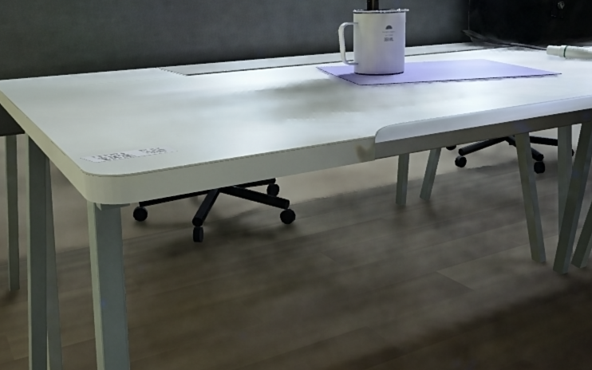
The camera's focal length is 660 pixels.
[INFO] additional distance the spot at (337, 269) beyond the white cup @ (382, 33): 107 cm
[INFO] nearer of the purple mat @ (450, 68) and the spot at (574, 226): the purple mat @ (450, 68)
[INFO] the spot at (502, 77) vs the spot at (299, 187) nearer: the spot at (502, 77)
